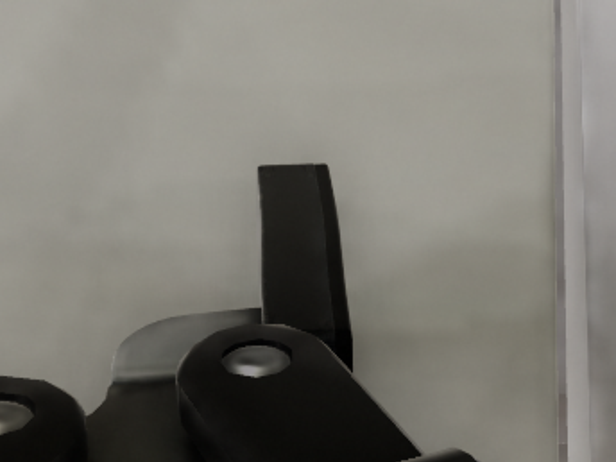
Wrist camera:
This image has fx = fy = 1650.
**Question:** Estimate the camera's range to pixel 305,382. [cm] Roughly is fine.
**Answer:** 12 centimetres.

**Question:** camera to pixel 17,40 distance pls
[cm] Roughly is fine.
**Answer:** 21 centimetres.

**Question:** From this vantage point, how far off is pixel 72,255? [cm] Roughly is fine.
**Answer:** 18 centimetres.

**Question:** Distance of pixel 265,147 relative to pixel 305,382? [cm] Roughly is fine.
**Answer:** 8 centimetres.

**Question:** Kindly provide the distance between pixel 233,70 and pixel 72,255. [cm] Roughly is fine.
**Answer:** 4 centimetres.

